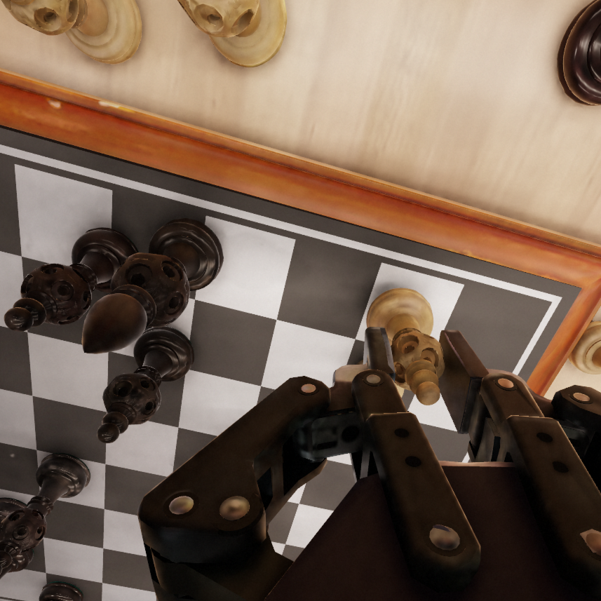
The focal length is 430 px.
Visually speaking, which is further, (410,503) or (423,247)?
(423,247)

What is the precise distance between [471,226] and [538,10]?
3.17 inches

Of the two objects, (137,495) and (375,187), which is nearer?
(375,187)

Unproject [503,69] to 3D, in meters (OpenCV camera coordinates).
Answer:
(0.083, -0.091, 0.182)

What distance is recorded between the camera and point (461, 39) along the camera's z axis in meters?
0.180

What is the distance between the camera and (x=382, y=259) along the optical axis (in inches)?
7.61

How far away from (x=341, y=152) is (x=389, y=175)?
0.077 ft

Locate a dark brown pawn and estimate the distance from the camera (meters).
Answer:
(598,71), 0.168 meters

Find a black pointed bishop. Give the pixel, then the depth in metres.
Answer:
[198, 261], 0.186 metres

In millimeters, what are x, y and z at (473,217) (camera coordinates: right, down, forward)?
(76, -35, 190)

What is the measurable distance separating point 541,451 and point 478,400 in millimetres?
40

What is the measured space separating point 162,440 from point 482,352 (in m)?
0.180

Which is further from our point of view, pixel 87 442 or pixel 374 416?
pixel 87 442

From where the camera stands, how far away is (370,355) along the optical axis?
13.8 centimetres

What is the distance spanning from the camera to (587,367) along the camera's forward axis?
0.701 ft

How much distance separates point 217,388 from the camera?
0.738 ft

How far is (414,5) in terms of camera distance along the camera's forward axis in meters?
0.178

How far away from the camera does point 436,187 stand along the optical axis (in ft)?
0.655

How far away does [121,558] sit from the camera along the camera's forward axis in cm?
28.2
